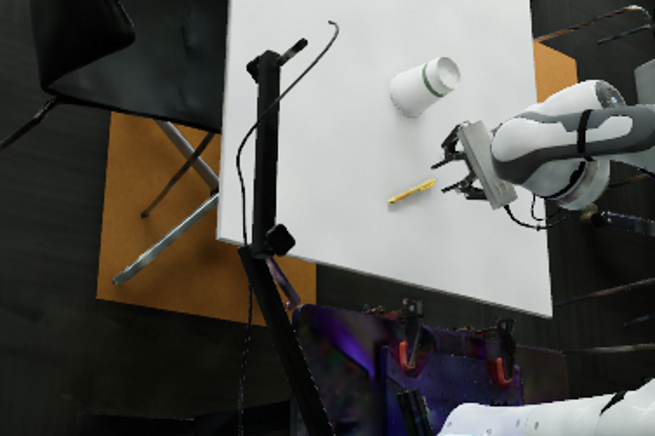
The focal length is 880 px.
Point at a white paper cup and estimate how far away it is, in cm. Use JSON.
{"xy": [423, 85], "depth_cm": 155.2}
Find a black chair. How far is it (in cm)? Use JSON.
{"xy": [94, 28], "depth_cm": 128.9}
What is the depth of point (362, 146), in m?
1.531
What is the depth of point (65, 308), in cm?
191.5
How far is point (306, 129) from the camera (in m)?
1.466
